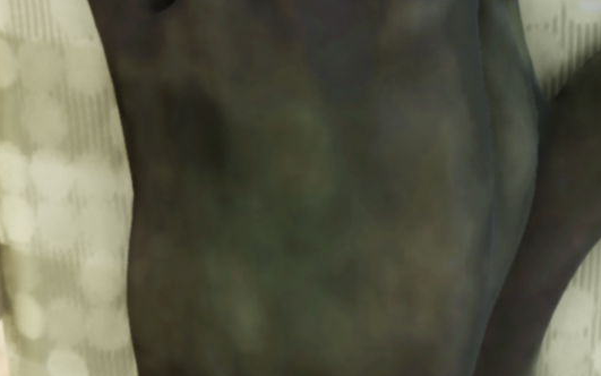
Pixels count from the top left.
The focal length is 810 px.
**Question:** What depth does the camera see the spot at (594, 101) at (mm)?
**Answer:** Depth: 203 millimetres.

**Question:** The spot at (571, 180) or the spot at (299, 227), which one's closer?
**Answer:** The closer one is the spot at (299, 227).

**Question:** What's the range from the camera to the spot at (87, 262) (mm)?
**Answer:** Estimated at 240 millimetres.

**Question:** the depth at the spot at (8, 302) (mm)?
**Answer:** Looks like 250 millimetres.

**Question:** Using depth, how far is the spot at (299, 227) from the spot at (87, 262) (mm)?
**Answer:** Best guess: 94 millimetres.

